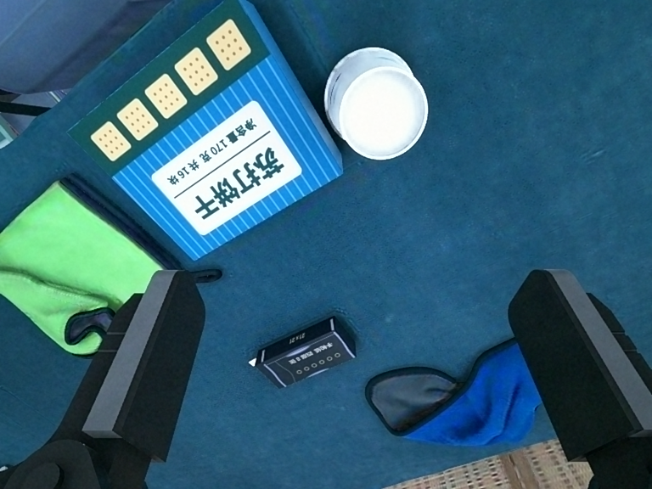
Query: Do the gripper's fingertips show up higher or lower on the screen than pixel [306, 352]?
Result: higher
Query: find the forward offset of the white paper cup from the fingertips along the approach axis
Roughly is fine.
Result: 14 cm
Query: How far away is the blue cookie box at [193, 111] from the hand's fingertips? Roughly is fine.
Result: 21 cm
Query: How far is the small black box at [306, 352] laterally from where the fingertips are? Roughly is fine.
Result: left by 3 cm
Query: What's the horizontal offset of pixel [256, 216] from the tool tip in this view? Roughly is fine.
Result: left by 7 cm
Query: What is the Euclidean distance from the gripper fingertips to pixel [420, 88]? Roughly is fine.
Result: 15 cm
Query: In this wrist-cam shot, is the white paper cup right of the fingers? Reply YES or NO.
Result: YES
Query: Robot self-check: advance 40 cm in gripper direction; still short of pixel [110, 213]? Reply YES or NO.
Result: NO
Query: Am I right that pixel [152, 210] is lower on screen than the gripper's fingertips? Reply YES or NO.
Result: NO
